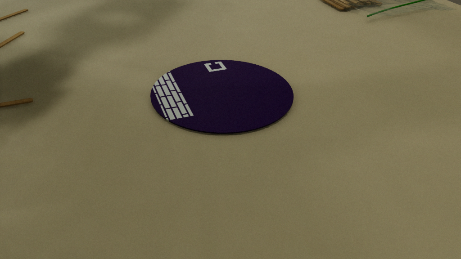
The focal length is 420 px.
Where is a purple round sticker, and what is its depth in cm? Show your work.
Location: (214, 89)
Endpoints: (150, 96), (293, 96)
Size in the image = 293 − 150 = 143 px
Physical size ≈ 11.7 cm
Distance from the camera = focal length × physical size ÷ size in the image = 420 × 11.7 ÷ 143 = 34.4 cm
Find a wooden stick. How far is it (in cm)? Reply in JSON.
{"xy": [26, 101], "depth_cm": 33.7}
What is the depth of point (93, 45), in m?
0.43
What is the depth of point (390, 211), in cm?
24.8
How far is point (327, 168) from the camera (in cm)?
27.9
